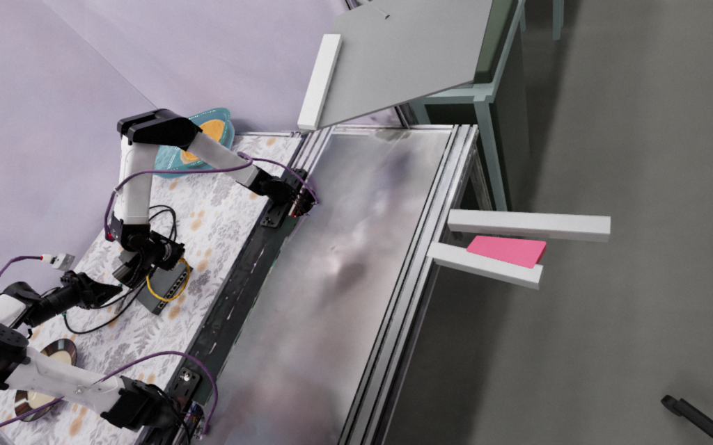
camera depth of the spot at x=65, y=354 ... 1.16 m
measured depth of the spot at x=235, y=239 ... 1.14 m
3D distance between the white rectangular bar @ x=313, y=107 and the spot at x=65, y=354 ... 1.09 m
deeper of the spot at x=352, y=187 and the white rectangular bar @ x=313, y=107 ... the spot at x=352, y=187
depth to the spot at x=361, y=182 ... 1.06 m
